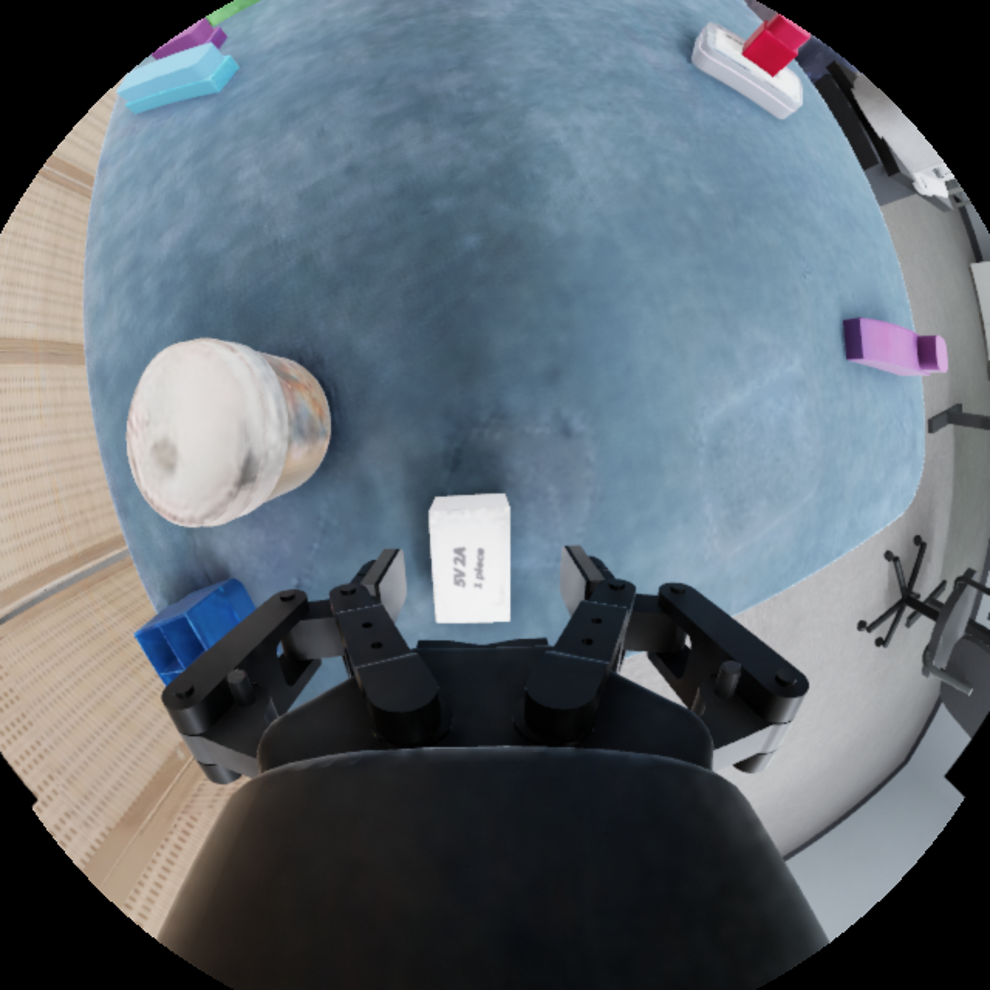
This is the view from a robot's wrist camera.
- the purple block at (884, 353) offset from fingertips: 287mm to the right, then 128mm up, then 28mm forward.
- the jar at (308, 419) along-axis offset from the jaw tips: 12mm.
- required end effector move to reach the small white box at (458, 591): 11mm to the left, then 19mm down, then 20mm forward.
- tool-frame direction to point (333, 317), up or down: Up.
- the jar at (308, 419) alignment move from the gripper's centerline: 74mm to the left, then 62mm up.
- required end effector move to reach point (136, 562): 258mm to the left, then 27mm down, then 45mm forward.
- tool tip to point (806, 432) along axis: 54mm.
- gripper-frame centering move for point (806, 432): 219mm to the right, then 62mm up.
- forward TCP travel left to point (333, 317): 49mm.
